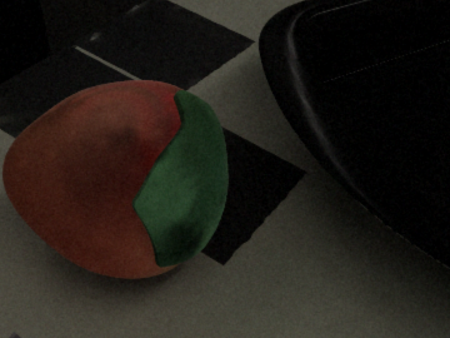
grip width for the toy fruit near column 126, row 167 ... 5 cm
